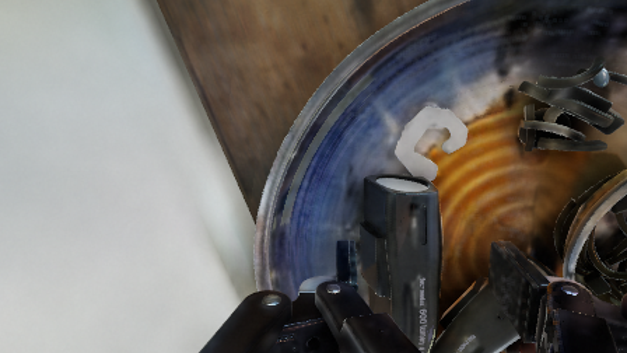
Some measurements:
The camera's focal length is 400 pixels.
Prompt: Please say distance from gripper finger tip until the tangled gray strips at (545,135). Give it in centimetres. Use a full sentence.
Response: The separation between the fingertips and the tangled gray strips at (545,135) measures 8.8 cm.

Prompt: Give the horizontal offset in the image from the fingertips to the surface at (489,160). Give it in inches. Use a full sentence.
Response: The lateral move that lines the hand up with the surface at (489,160) is 1.7 in right.

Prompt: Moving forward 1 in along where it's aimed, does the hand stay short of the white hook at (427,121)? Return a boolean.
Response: true

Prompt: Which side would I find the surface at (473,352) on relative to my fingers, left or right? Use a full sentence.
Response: To bring the tool in line with the surface at (473,352), nudge it right.

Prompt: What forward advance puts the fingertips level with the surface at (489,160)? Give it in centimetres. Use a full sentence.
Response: Along the tool axis, the surface at (489,160) sits beyond the tool tip by 5.3 cm.

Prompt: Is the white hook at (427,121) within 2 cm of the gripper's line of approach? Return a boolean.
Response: false

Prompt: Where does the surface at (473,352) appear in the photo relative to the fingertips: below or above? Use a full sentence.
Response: In the photo, the surface at (473,352) is below the fingertips.

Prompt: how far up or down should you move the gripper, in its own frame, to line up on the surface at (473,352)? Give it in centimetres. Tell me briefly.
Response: It's 6.4 cm down in the gripper's frame.

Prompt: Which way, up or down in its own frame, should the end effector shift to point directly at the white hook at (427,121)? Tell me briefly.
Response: Shift up.

